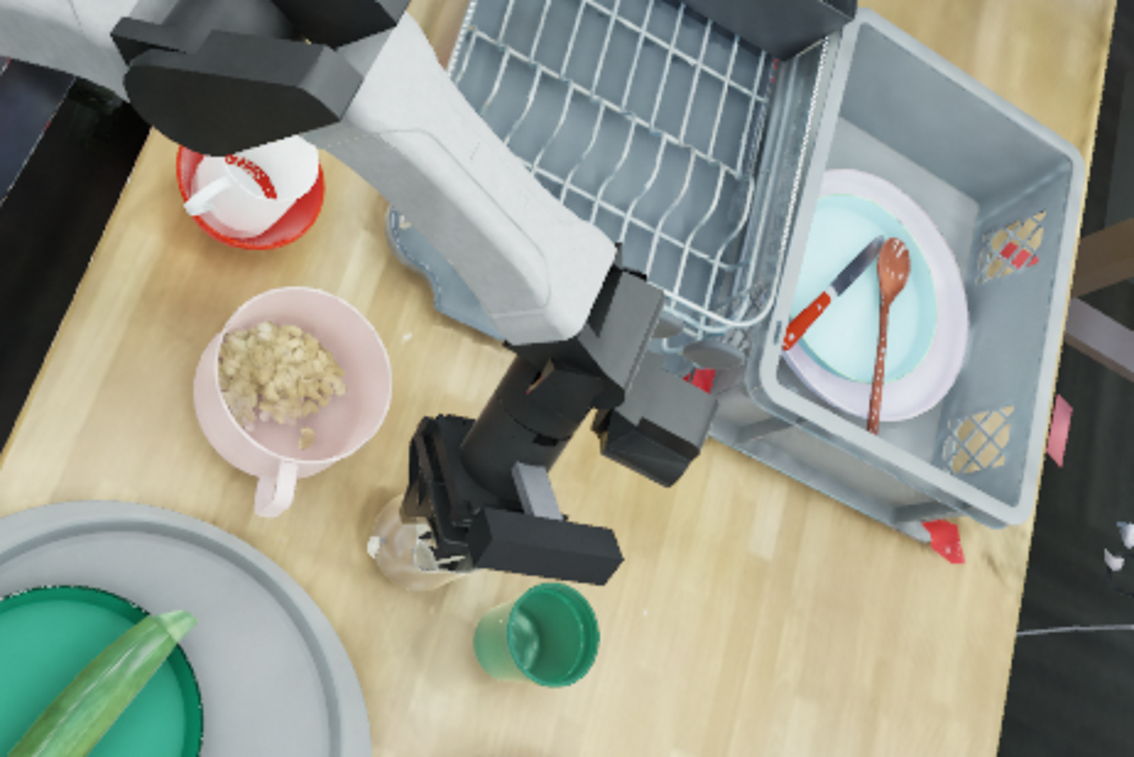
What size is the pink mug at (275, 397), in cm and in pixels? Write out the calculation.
Physical span ≈ 14.1 cm
Edge pixels: (213, 448), (369, 321)
Span in the image = √((369 - 213)² + (448 - 321)²) = 201 px
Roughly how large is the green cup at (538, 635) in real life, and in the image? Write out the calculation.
Physical span ≈ 9.8 cm
Edge pixels: (472, 635), (599, 635)
Span in the image = 599 - 472 = 127 px
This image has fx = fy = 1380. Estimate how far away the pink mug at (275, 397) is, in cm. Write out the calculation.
Depth = focal length × physical span / span in the image = 1380 × 14.1 / 201 = 96.8 cm
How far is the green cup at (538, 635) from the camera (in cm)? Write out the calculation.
Depth = focal length × physical span / span in the image = 1380 × 9.8 / 127 = 106.5 cm
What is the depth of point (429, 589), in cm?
103.3
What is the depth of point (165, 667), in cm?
94.3
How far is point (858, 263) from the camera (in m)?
1.296
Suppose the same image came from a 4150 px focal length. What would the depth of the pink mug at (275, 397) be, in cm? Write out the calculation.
Depth = focal length × physical span / span in the image = 4150 × 14.1 / 201 = 291.1 cm
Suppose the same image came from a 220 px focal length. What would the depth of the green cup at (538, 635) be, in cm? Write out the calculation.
Depth = focal length × physical span / span in the image = 220 × 9.8 / 127 = 17.0 cm
